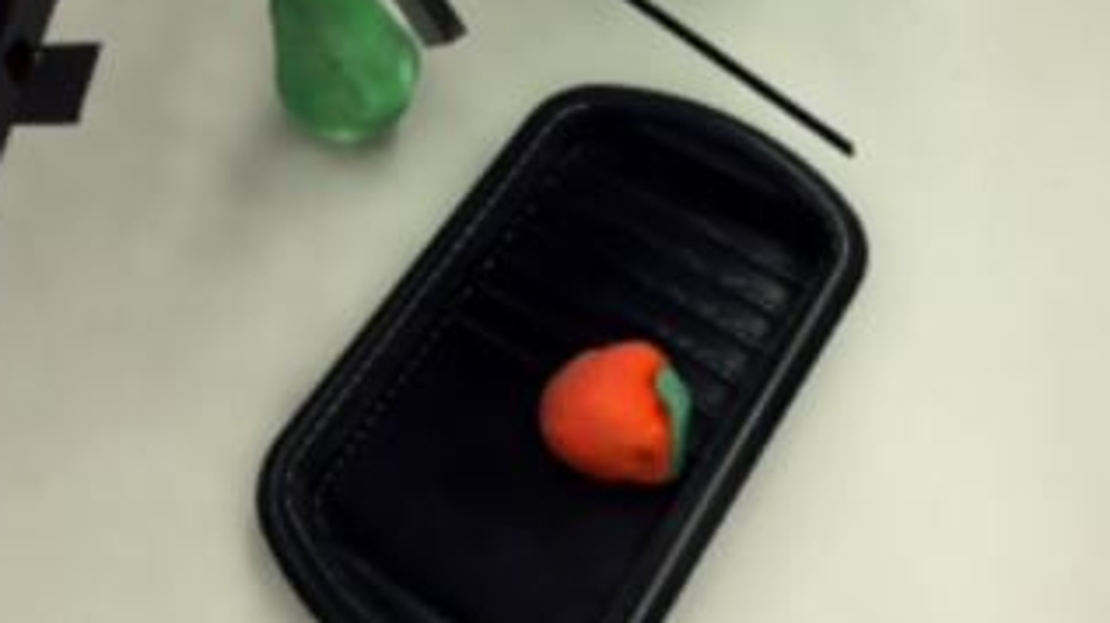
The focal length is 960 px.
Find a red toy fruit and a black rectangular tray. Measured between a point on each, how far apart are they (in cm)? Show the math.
Red toy fruit: at (628, 407), depth ~ 33.2 cm
Black rectangular tray: at (509, 554), depth ~ 36.2 cm
Offset across the image ~ 7.3 cm
Depth offset = 36.2 - 33.2 = 3.0 cm
Total distance = sqrt(offset across the image**2 + depth offset**2) = sqrt(7.3**2 + 3.0**2) = 7.9 cm
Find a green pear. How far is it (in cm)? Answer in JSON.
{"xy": [337, 89], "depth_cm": 40.9}
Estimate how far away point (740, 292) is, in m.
0.396
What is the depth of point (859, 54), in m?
0.447
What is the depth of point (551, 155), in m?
0.418
